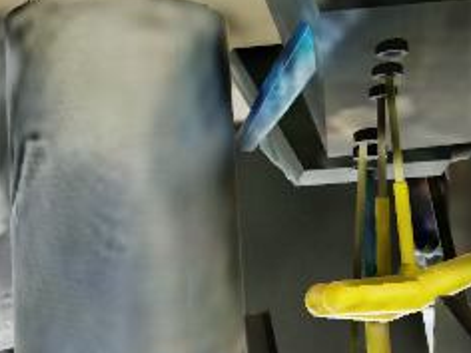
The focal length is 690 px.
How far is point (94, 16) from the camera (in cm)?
25.4
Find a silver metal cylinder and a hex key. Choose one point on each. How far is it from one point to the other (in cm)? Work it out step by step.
Silver metal cylinder: at (146, 156), depth: about 25.2 cm
Hex key: at (384, 294), depth: about 23.2 cm
Difference in the image plane: about 9.6 cm
Depth difference = 25.2 - 23.2 = 2.0 cm
Straight-line distance = sqrt(difference in the image plane^2 + depth difference^2) = sqrt(9.6^2 + 2.0^2) = 9.8 cm
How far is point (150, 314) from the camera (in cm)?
24.7
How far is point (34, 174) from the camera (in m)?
0.255
